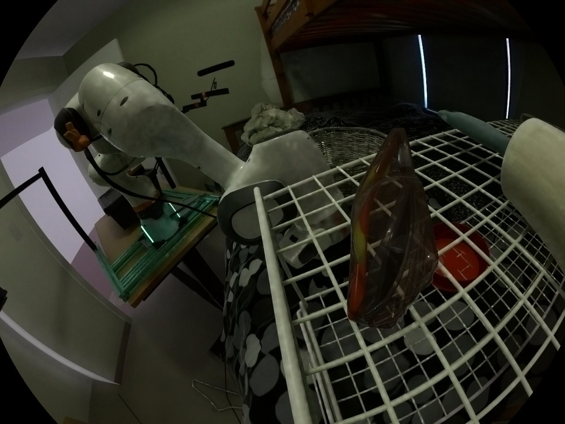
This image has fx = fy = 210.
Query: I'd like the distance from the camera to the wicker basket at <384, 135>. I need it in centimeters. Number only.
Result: 46.6
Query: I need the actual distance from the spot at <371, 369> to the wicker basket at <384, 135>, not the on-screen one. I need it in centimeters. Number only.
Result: 52.5
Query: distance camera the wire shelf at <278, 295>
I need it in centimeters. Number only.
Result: 8.6
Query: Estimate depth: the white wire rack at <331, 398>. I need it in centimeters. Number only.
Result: 16.2
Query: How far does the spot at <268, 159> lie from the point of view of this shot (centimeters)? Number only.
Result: 25.7
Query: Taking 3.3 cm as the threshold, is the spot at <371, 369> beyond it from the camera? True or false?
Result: True.
